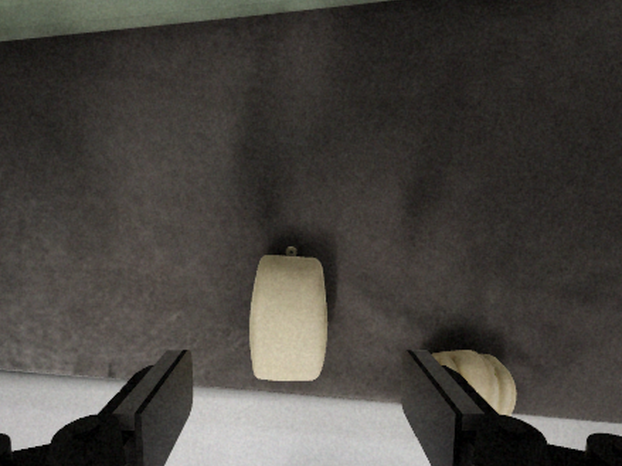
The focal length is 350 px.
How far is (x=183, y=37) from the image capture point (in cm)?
18.2

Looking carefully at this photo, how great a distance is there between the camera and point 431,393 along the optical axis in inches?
3.61

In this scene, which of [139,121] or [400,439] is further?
[400,439]

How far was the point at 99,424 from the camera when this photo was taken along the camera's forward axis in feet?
0.222

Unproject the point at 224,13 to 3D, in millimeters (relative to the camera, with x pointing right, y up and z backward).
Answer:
(-38, 95, -150)

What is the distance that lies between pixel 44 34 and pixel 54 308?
0.139m

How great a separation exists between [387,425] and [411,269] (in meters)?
0.094

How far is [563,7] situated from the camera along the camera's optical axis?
19.4cm

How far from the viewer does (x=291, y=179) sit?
191 mm

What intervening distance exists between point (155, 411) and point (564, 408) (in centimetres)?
23.7

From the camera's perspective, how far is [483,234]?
0.200m

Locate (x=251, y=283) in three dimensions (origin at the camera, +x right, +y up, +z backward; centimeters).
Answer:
(-3.5, -2.9, -19.4)

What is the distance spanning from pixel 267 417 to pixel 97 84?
0.684ft

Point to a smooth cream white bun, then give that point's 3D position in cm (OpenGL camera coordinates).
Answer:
(286,296), at (-1.2, -2.9, -15.6)

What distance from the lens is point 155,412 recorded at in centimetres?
8.2

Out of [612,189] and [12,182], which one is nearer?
[12,182]

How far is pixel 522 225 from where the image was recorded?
0.661 ft
